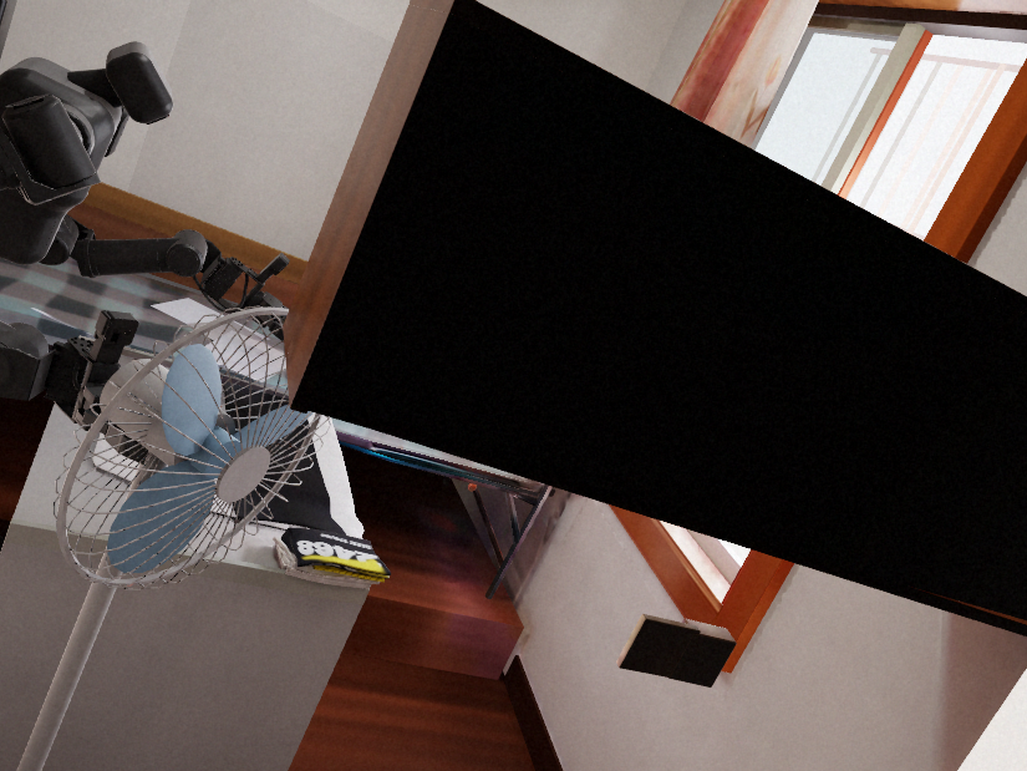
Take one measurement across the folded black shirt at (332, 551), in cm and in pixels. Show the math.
Real span ≈ 16.9 cm
Endpoints: (285, 544), (379, 558)
Span in pixels = √((379 − 285)² + (558 − 544)²) = 95 px
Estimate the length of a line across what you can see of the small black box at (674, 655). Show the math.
Real span ≈ 7.8 cm
Endpoints: (670, 678), (683, 619)
Span in pixels = √((683 − 670)² + (678 − 619)²) = 60 px
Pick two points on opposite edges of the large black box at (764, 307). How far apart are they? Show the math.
Real span ≈ 42.9 cm
Endpoints: (679, 526), (814, 181)
Span in pixels = √((814 − 679)² + (526 − 181)²) = 370 px
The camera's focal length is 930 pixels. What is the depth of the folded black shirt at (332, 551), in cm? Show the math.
Depth = focal length × real span / span in pixels = 930 × 16.9 / 95 = 165.4 cm
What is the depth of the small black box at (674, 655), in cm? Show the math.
Depth = focal length × real span / span in pixels = 930 × 7.8 / 60 = 120.9 cm
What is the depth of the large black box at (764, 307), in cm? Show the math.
Depth = focal length × real span / span in pixels = 930 × 42.9 / 370 = 107.8 cm
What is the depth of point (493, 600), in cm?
298.5
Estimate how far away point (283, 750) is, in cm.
178.0
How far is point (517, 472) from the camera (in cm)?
102.6
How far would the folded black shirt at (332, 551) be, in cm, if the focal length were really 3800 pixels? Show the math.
Depth = focal length × real span / span in pixels = 3800 × 16.9 / 95 = 676.0 cm
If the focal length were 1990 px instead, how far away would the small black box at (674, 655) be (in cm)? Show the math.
Depth = focal length × real span / span in pixels = 1990 × 7.8 / 60 = 258.7 cm
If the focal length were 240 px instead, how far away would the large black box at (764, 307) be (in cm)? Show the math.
Depth = focal length × real span / span in pixels = 240 × 42.9 / 370 = 27.8 cm
